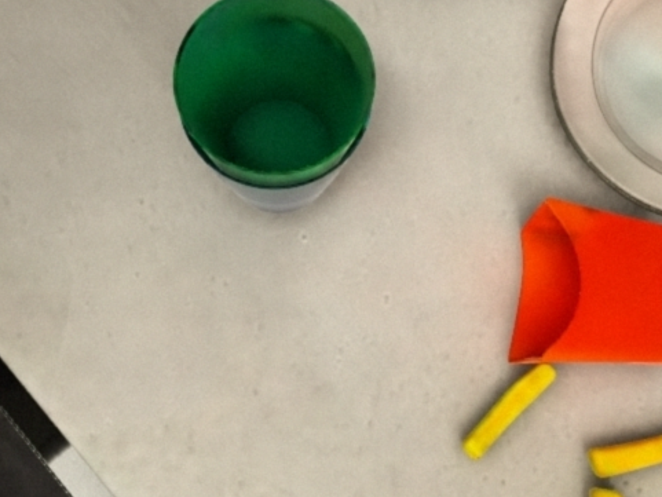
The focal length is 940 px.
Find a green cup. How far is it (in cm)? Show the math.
Position in the image: (255, 62)
Edges: (188, 28), (354, 136)
Apparent size = √((354 - 188)² + (136 - 28)²) = 198 px
Physical size ≈ 8.2 cm
Distance from the camera = focal length × physical size / apparent size = 940 × 8.2 / 198 = 38.9 cm
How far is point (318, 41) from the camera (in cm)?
40.0
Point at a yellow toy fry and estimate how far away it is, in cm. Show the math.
Position in the image: (541, 376)
Edges: (466, 452), (549, 365)
Apparent size = √((549 - 466)² + (452 - 365)²) = 120 px
Physical size ≈ 5.5 cm
Distance from the camera = focal length × physical size / apparent size = 940 × 5.5 / 120 = 43.1 cm
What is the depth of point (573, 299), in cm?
44.7
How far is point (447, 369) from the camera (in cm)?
44.4
